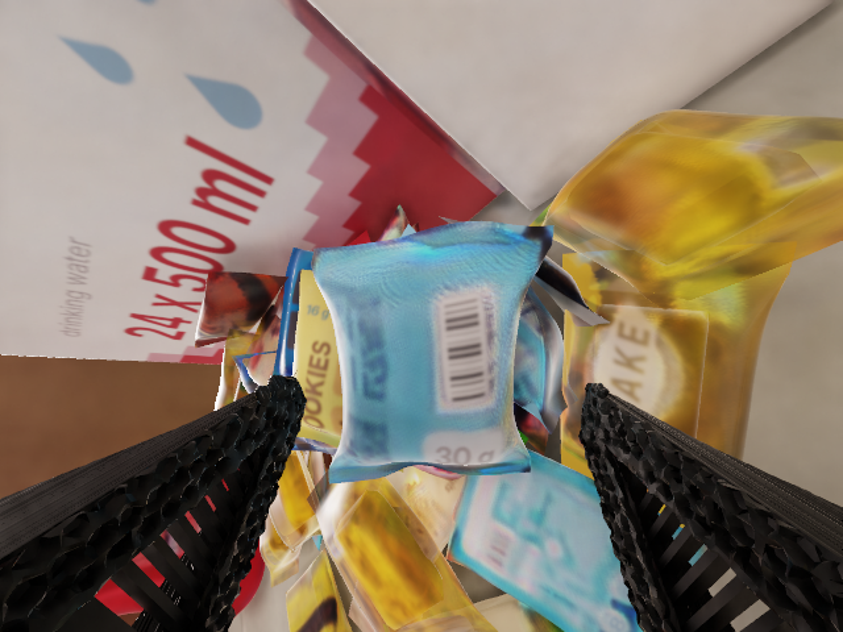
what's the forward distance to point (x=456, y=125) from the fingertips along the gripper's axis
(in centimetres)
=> 8.4 centimetres.
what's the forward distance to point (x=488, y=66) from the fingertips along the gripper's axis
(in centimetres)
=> 7.5 centimetres.
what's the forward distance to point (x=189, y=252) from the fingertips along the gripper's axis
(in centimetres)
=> 10.0 centimetres.
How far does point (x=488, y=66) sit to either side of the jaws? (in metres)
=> 0.016 metres to the right.
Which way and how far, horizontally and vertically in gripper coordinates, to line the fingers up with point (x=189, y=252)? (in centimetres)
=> 15.8 centimetres to the left; 1.4 centimetres up.
